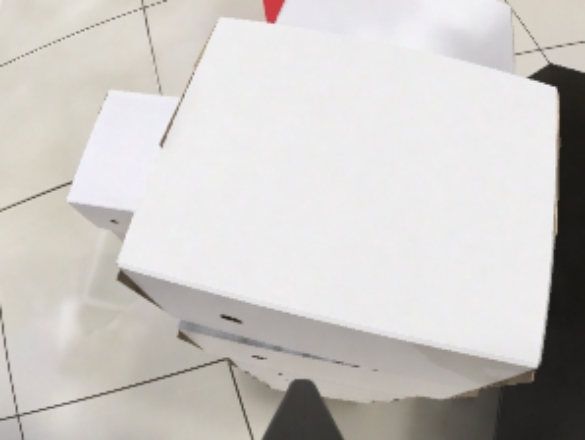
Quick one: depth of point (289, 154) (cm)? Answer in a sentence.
Point (289, 154) sits 16.4 centimeters from the camera.
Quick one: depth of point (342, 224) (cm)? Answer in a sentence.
Point (342, 224) sits 15.4 centimeters from the camera.
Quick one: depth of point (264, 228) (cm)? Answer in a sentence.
Point (264, 228) sits 15.5 centimeters from the camera.
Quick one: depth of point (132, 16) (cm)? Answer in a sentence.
Point (132, 16) sits 102.9 centimeters from the camera.
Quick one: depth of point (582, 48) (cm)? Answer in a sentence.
Point (582, 48) sits 94.5 centimeters from the camera.
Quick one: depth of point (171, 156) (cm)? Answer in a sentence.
Point (171, 156) sits 16.7 centimeters from the camera.
